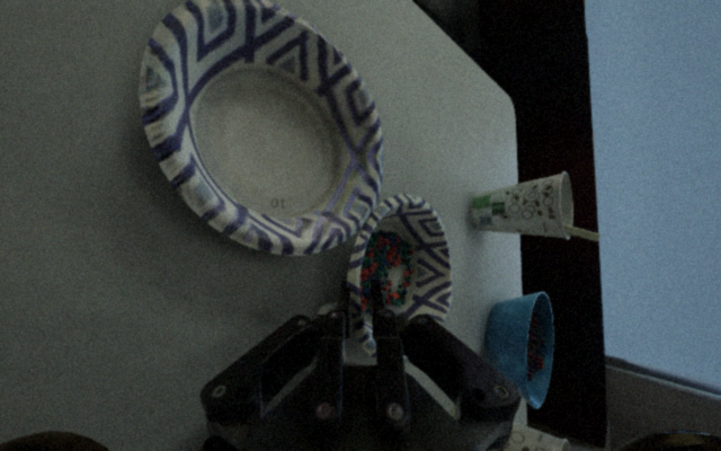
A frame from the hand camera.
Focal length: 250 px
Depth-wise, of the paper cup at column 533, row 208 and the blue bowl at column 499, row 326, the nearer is the paper cup.
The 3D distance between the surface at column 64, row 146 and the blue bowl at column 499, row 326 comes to 48.8 centimeters.
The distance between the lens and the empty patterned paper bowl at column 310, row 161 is 19.6 centimeters.
